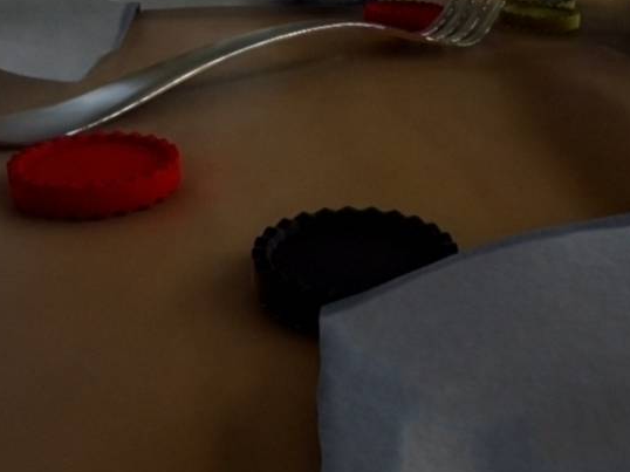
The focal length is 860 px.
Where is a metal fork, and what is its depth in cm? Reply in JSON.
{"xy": [82, 110], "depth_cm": 21.0}
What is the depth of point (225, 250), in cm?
14.7
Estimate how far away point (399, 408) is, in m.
0.088
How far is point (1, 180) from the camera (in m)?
0.174
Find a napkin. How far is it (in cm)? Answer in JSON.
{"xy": [86, 27], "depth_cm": 28.8}
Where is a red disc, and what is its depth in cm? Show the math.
Location: (59, 185)
Opposite edges: (8, 181), (180, 166)
Span in the image = √((180 - 8)² + (181 - 166)²) = 173 px
True span ≈ 3.1 cm
Depth = focal length · true span / span in the image = 860 · 3.1 / 173 = 15.4 cm
